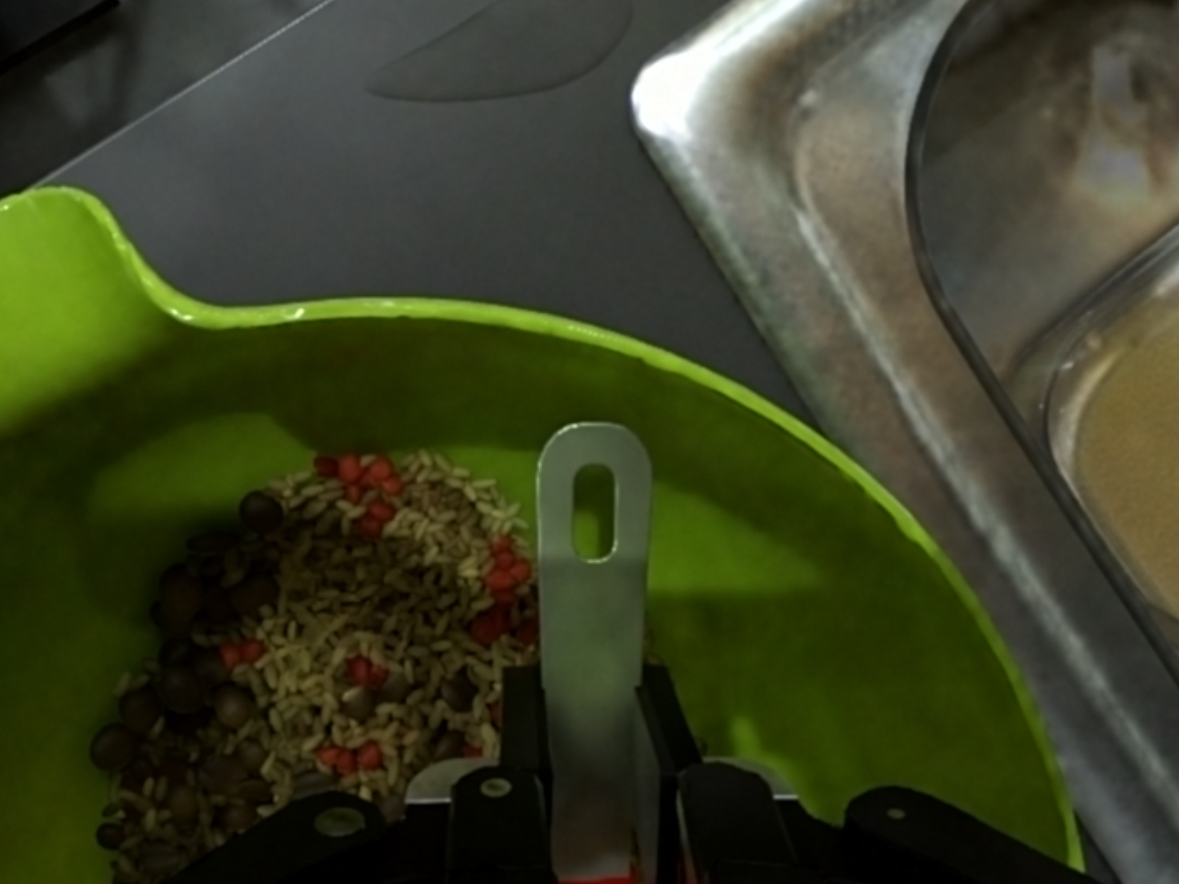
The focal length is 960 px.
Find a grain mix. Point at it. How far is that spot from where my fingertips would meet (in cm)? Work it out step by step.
Where the fingertips would meet: pixel (584, 725), depth ≈ 16.1 cm
Grain mix: pixel (415, 715), depth ≈ 19.9 cm
Ahead = object depth − fingertip depth = 19.9 − 16.1 = 3.8 cm
Right of the fingertips ≈ -3.2 cm
Down from the fingertips ≈ 1.3 cm
Total distance = √(ahead² + right² + down²) = √(3.8² + (-3.2)² + 1.3²) = 5.1 cm
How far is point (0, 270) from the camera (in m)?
0.13
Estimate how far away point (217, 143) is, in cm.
20.3
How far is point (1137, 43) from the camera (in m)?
0.36
